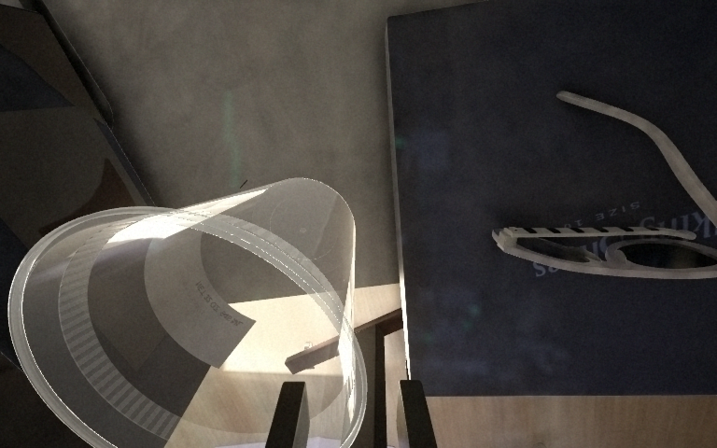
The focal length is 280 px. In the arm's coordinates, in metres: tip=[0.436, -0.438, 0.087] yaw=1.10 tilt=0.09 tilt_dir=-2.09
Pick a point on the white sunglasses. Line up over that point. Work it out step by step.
White sunglasses: at (686, 255)
Spot straight below the gripper: (371, 240)
Error right in the image: about 0.175 m
Error up in the image: about 0.020 m (measured parallel to the ground, though from here the point appears below the landing spot)
Image right, in the arm's axes = (cos(yaw), sin(yaw)) = (cos(1.10), sin(1.10)) = (0.454, 0.891)
Image up, in the arm's axes = (-sin(yaw), cos(yaw)) = (-0.891, 0.454)
Move = error right * image right + error up * image up = 0.175 * (0.454, 0.891) + 0.020 * (-0.891, 0.454) = (0.062, 0.165) m
Goal = tip + move = (0.436, -0.438) + (0.062, 0.165) = (0.498, -0.273) m
Length of the move = sqrt(0.062^2 + 0.165^2) = 0.176 m
Lined up before the move (within 0.02 m)? 0.176 >= 0.02, so no
